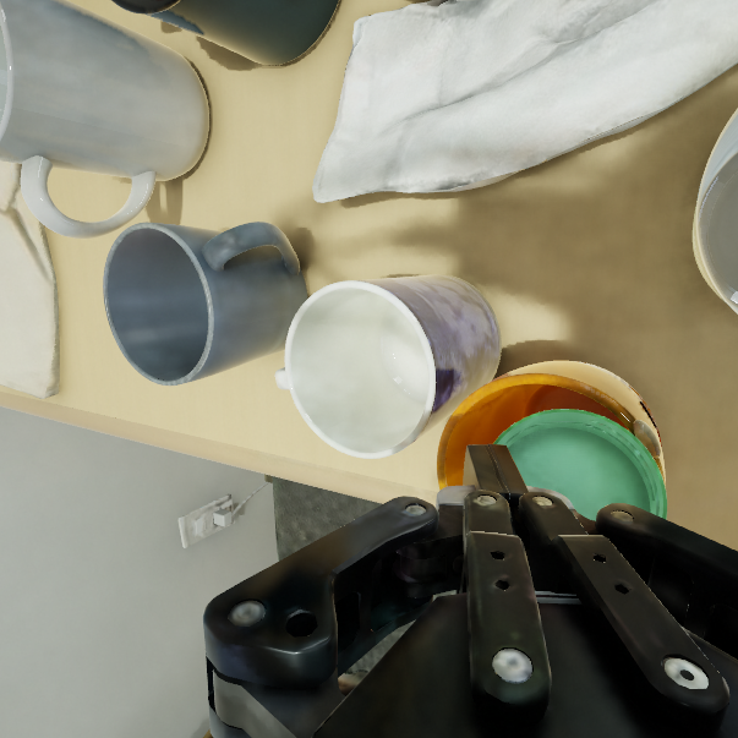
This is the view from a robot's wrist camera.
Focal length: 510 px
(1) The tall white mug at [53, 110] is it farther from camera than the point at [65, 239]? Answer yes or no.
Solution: No.
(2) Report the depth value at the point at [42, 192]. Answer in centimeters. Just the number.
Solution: 29.7
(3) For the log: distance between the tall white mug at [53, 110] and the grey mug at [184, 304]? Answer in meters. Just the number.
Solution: 0.121
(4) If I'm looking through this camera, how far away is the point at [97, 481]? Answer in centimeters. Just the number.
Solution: 78.8
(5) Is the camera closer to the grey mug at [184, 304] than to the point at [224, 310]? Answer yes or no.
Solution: No.
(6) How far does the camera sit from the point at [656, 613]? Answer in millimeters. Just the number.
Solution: 81
